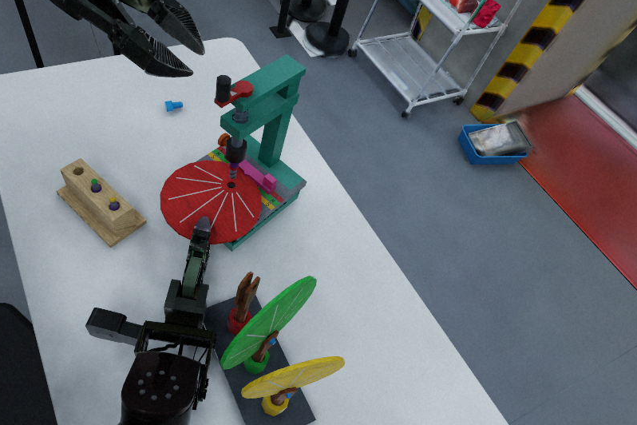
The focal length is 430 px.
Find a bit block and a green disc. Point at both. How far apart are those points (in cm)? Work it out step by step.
Bit block: at (98, 212), depth ≈ 72.0 cm
Green disc: at (278, 313), depth ≈ 49.3 cm
Difference across the image ≈ 32.1 cm
Depth difference = 72.0 - 49.3 = 22.7 cm
Distance = sqrt(difference across the image^2 + depth difference^2) = sqrt(32.1^2 + 22.7^2) = 39.3 cm
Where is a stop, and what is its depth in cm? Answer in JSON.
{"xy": [267, 187], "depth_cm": 76.2}
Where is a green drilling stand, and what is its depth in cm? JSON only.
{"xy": [258, 92], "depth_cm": 59.1}
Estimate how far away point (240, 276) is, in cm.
74.0
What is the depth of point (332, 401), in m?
0.652
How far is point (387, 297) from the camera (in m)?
0.762
